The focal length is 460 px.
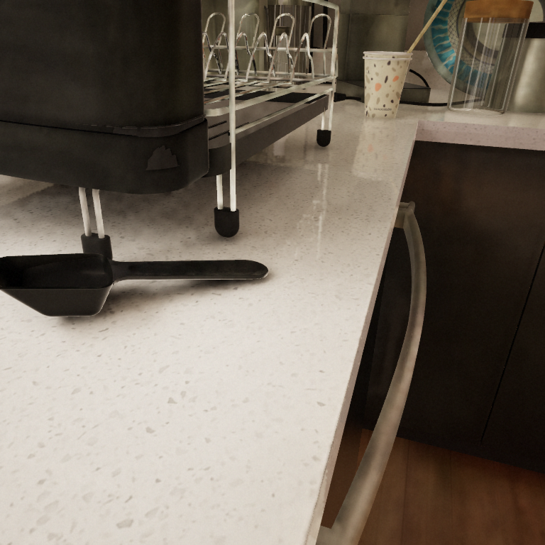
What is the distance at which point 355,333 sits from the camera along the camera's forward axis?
9.47 inches

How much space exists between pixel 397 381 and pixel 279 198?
201 mm

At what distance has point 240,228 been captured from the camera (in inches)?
14.36

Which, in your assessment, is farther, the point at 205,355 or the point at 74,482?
the point at 205,355

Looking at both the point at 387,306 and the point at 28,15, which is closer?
the point at 28,15

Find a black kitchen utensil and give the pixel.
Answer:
(91, 282)

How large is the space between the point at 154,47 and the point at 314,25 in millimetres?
1376

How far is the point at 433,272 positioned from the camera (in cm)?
103.1

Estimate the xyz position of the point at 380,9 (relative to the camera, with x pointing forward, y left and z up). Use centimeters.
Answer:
(111.6, -26.1, 63.8)

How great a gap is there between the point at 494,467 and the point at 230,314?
1.304 m

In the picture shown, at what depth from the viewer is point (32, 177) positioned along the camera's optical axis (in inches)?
10.75

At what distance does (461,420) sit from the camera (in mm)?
1178

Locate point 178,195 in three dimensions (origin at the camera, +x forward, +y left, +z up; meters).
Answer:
(0.435, 0.089, 0.073)

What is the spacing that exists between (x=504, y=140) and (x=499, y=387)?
594 mm

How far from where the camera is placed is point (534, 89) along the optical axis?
950 mm

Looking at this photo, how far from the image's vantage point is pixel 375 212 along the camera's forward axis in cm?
40.6

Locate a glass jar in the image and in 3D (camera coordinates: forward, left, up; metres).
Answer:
(492, 76), at (0.892, -0.426, 0.379)

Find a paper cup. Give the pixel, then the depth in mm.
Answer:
[380, 70], 822 mm

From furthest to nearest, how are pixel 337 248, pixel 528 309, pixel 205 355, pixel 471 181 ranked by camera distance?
pixel 528 309
pixel 471 181
pixel 337 248
pixel 205 355

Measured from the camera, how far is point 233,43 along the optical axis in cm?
28.4
